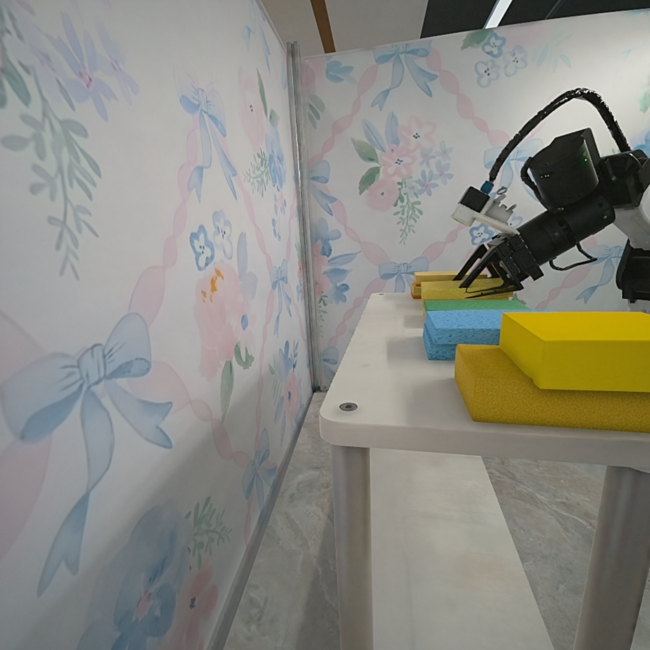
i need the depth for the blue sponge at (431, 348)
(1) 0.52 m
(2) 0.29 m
2

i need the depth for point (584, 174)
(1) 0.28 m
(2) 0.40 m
2

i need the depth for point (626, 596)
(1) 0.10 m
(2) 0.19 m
2

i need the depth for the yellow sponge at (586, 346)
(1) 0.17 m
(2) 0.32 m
1

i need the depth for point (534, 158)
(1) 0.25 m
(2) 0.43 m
2

